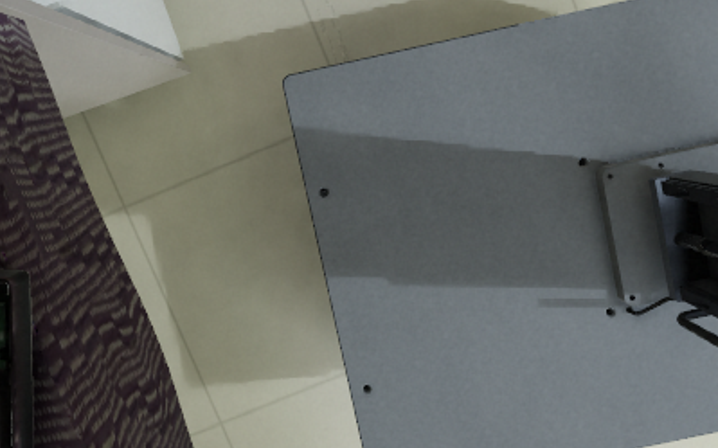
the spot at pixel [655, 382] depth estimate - 0.70 m.
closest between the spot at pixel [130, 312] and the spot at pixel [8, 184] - The spot at pixel [8, 184].
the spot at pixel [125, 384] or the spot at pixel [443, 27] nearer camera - The spot at pixel [125, 384].
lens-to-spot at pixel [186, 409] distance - 1.00 m.
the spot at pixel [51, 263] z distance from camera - 0.24 m.
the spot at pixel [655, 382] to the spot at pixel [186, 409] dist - 0.77 m.
